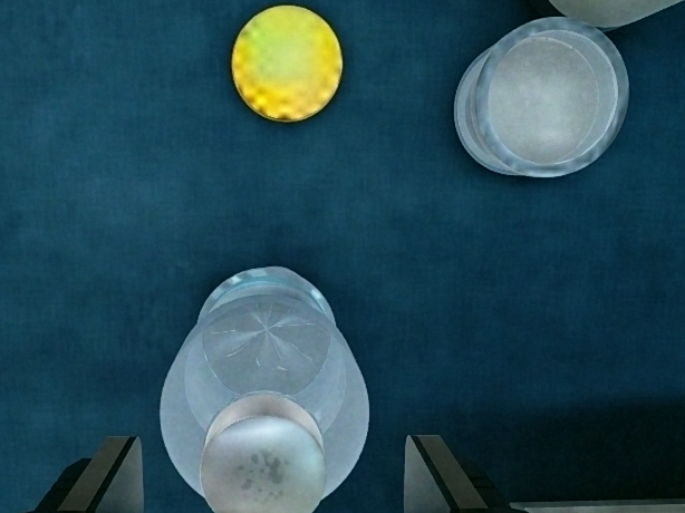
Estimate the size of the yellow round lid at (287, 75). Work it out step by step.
Physical size ~ 4.8 cm
Endpoints: (287, 5), (287, 121)
Size in pixels = 121 - 5 = 116 px
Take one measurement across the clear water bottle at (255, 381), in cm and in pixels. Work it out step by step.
Physical size ~ 5.6 cm
Endpoints: (165, 380), (364, 384)
Size in pixels = sqrt((364 - 165)**2 + (384 - 380)**2) = 199 px
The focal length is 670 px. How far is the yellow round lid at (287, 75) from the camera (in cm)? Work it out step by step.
Depth = focal length * physical size / size in pixels = 670 * 4.8 / 116 = 27.7 cm
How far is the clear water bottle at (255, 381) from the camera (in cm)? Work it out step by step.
Depth = focal length * physical size / size in pixels = 670 * 5.6 / 199 = 18.9 cm
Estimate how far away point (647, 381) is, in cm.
32.4
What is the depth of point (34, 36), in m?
0.294
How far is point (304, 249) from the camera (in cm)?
31.1
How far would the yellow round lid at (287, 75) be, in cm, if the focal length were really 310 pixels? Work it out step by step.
Depth = focal length * physical size / size in pixels = 310 * 4.8 / 116 = 12.8 cm
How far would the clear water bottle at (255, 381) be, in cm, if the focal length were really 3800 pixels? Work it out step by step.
Depth = focal length * physical size / size in pixels = 3800 * 5.6 / 199 = 106.9 cm
